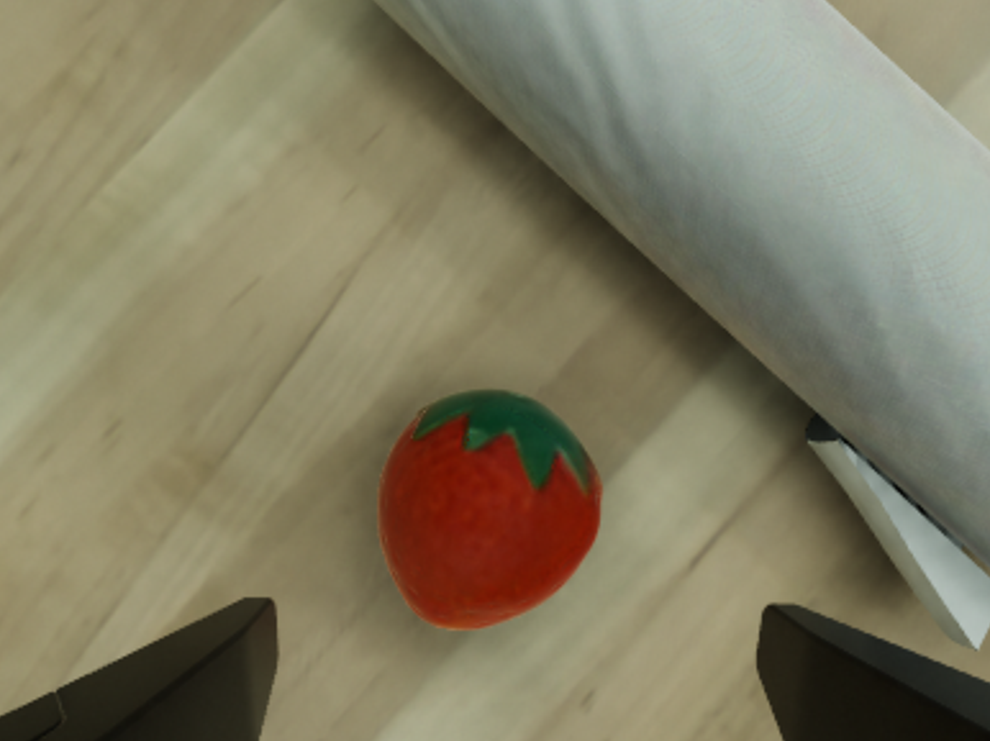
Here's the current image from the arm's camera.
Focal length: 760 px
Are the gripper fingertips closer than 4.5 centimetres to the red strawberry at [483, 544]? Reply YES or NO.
YES
